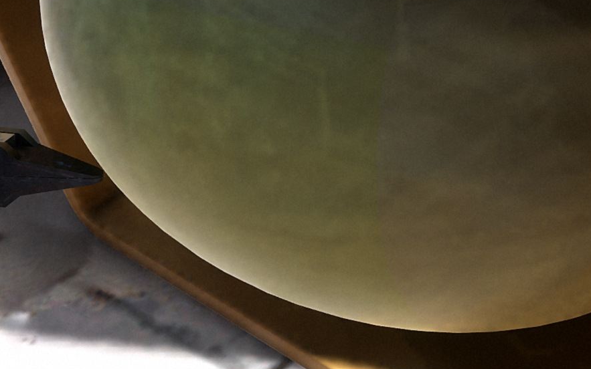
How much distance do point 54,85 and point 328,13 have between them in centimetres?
28.4

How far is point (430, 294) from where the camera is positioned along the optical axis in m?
0.359

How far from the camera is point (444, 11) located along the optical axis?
11.97 inches

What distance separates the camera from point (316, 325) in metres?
0.489

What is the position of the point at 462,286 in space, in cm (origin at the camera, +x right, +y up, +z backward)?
(5.6, -3.4, -35.2)

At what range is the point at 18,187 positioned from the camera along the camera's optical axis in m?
0.371

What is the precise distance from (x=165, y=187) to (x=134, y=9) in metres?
0.067

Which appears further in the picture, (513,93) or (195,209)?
(195,209)

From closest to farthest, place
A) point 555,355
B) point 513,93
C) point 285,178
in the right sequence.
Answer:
point 513,93
point 285,178
point 555,355

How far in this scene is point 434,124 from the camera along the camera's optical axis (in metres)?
0.313

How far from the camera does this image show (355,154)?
0.325 meters

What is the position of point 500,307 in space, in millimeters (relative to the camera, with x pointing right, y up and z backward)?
(71, -43, -365)

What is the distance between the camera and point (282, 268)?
0.376 meters

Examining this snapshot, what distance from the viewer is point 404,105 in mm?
313

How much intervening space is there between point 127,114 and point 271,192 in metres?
0.066

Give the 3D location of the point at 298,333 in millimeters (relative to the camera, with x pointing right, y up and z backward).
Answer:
(1, -70, -488)

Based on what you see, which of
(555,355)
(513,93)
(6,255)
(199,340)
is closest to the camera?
(513,93)

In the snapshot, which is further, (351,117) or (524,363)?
(524,363)

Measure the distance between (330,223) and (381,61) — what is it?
0.200ft

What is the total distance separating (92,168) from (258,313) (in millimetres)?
157

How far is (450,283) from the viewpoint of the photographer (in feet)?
1.152

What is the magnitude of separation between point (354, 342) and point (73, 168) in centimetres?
16.7

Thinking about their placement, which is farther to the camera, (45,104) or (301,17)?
(45,104)
